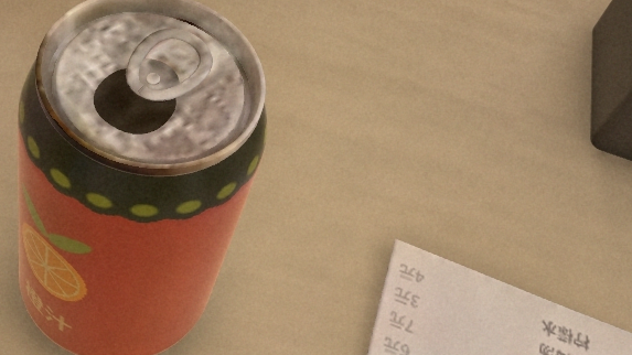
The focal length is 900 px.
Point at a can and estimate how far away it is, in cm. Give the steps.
Location: (157, 186)
Edge pixels: (17, 176), (255, 176)
Apparent size = 255 - 17 = 238 px
Real size: about 6.1 cm
Distance = focal length * real size / apparent size = 900 * 6.1 / 238 = 23.1 cm
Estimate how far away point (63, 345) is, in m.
0.284
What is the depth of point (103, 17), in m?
0.234
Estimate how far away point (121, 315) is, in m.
0.259
